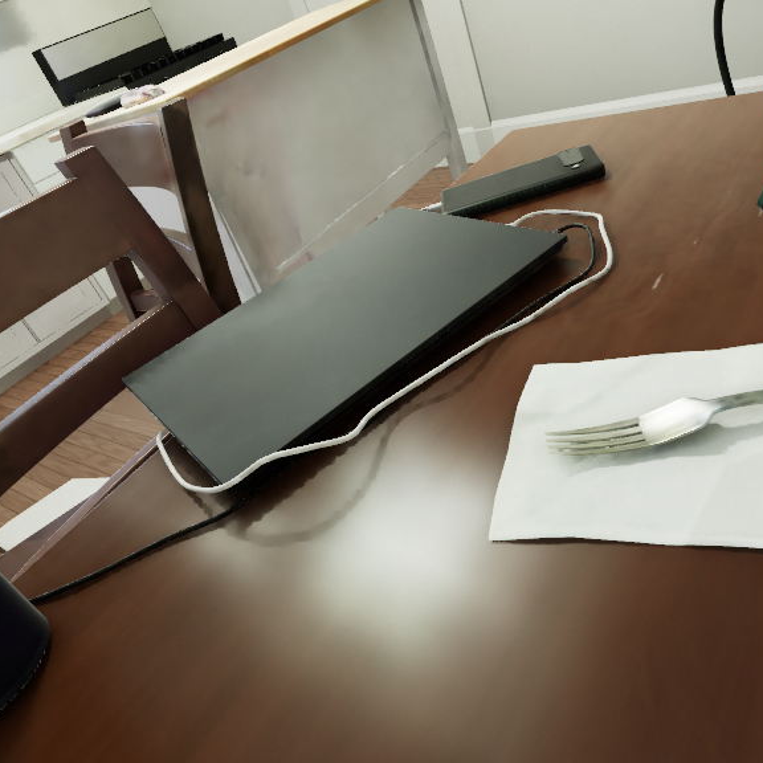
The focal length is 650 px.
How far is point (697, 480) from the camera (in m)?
0.310
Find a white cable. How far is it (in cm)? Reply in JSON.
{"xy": [541, 310], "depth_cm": 47.1}
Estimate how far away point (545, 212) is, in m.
0.594
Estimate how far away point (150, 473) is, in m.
0.479
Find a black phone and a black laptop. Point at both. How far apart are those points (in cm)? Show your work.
Black phone: at (562, 175), depth ≈ 64.2 cm
Black laptop: at (411, 266), depth ≈ 56.0 cm
Offset in the image plane ≈ 18.4 cm
Depth offset = 64.2 − 56.0 = 8.2 cm
Distance = √(offset in the image plane² + depth offset²) = √(18.4² + 8.2²) = 20.1 cm
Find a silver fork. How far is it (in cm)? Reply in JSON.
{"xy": [652, 423], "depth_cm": 34.1}
